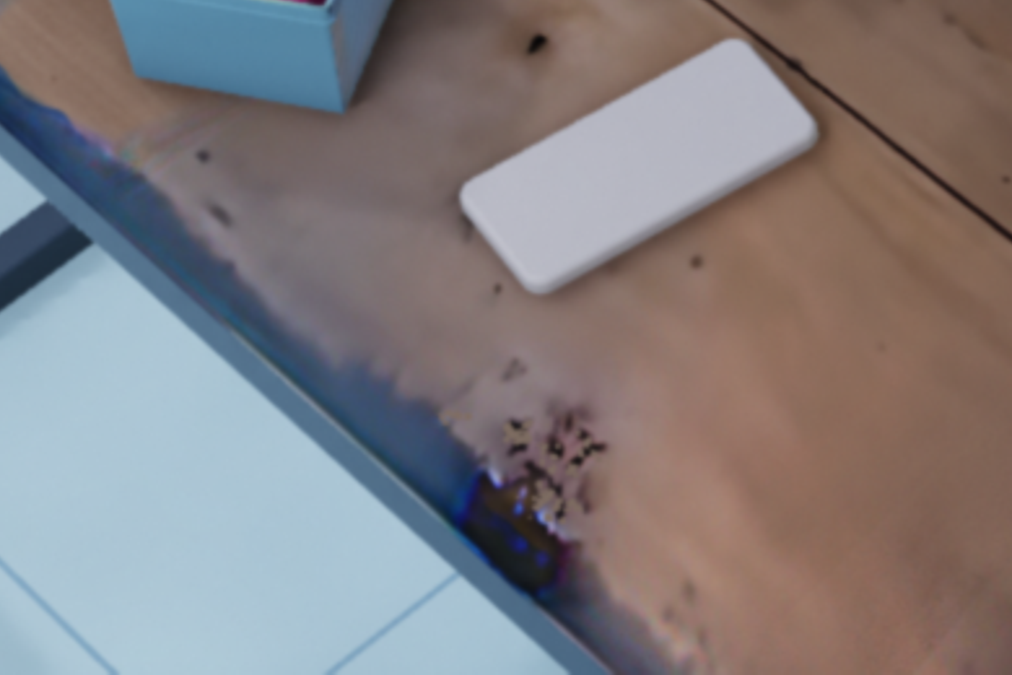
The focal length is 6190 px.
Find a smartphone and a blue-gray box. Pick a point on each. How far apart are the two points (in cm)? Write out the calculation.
Smartphone: at (631, 162), depth ≈ 293.1 cm
Blue-gray box: at (289, 68), depth ≈ 297.8 cm
Gap in the image plane ≈ 16.6 cm
Depth gap = 297.8 − 293.1 = 4.7 cm
Straight-line distance = √(gap in the image plane² + depth gap²) = √(16.6² + 4.7²) = 17.3 cm
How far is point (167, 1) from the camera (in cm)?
296.8
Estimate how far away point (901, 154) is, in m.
2.92
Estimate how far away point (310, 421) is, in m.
2.90
